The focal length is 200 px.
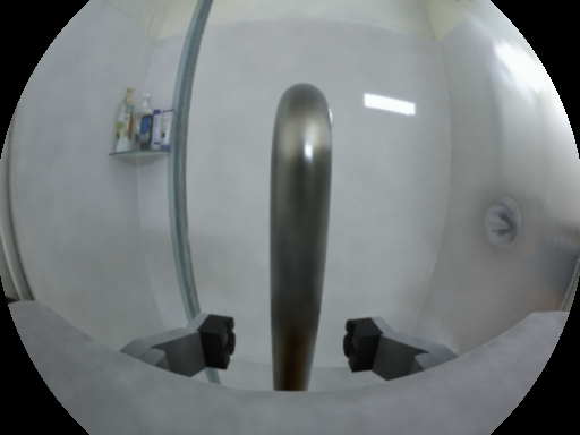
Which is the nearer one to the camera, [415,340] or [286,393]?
[286,393]

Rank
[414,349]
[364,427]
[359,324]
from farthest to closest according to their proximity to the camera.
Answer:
1. [359,324]
2. [414,349]
3. [364,427]

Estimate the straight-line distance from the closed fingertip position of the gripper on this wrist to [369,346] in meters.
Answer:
0.04

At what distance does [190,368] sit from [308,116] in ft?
0.30

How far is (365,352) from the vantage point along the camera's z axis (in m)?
0.06

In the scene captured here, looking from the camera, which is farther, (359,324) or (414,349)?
(359,324)

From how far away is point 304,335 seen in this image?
0.06m

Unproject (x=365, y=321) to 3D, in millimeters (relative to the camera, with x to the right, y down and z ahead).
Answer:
(30, 42, 71)

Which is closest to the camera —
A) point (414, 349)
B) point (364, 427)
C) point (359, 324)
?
point (364, 427)

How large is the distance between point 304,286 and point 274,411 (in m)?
0.04

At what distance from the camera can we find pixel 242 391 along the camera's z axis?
27 millimetres

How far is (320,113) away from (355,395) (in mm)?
68

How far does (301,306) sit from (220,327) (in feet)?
0.10

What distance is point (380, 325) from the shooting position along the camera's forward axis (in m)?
0.07

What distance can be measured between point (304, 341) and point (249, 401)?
4.2 centimetres

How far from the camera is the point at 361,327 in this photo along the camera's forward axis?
6.6cm

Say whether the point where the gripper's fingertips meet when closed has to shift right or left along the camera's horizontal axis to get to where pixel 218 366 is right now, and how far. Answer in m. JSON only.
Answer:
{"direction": "left", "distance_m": 0.027}

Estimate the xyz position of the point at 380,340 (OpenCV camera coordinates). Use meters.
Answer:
(0.032, 0.044, 0.059)

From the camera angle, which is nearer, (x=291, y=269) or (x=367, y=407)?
(x=367, y=407)

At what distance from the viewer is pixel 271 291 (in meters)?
0.06

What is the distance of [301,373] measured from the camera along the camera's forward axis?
0.221 ft

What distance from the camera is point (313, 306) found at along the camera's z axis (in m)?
0.06

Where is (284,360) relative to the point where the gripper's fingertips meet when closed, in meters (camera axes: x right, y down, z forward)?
(-0.002, 0.006, -0.013)

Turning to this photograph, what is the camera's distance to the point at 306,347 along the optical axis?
0.210 ft

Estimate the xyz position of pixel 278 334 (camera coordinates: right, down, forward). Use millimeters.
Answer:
(-4, 42, 64)
